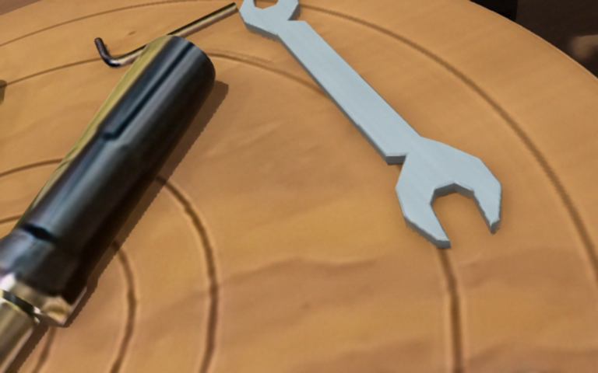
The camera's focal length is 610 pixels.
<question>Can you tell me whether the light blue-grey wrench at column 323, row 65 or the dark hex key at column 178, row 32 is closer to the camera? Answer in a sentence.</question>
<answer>Of the two, the light blue-grey wrench at column 323, row 65 and the dark hex key at column 178, row 32, the one nearest the camera is the light blue-grey wrench.</answer>
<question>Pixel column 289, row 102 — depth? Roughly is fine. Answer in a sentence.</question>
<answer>Relative to the camera, pixel column 289, row 102 sits at a depth of 19cm.</answer>
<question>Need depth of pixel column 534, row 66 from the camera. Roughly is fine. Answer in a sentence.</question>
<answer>Measured from the camera, pixel column 534, row 66 is 17cm away.</answer>
